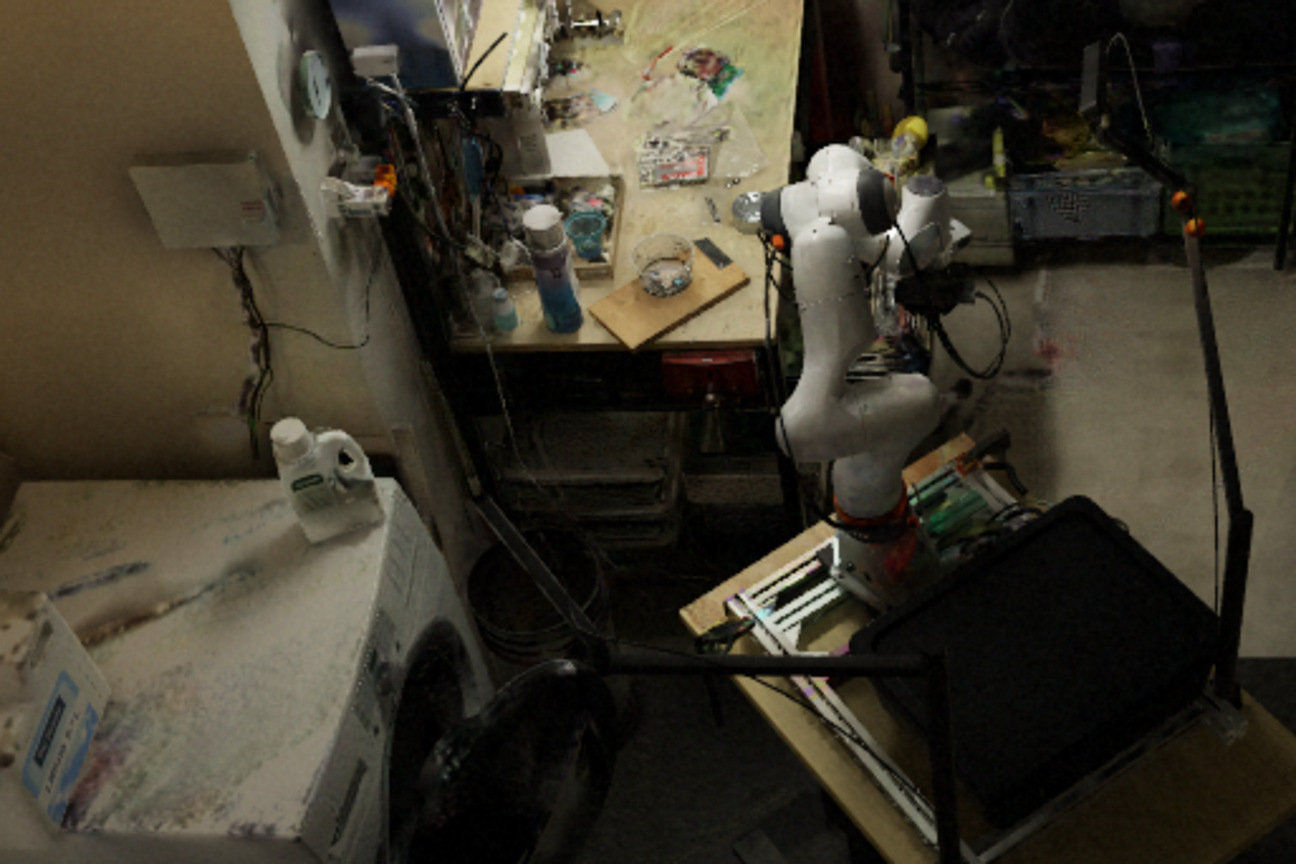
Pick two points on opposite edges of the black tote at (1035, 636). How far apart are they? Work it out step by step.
True size ≈ 37.5 cm
Edge pixels: (978, 553), (1116, 754)
Size in the image = √((1116 − 978)² + (754 − 553)²) = 244 px
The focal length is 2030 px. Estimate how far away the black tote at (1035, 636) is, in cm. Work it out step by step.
Distance = focal length × true size ÷ size in the image = 2030 × 37.5 ÷ 244 = 312.0 cm
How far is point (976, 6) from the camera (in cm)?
438.0
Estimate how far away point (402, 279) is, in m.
3.52
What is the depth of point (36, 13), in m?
2.83
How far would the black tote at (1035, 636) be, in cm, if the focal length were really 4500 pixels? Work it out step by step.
Distance = focal length × true size ÷ size in the image = 4500 × 37.5 ÷ 244 = 691.6 cm
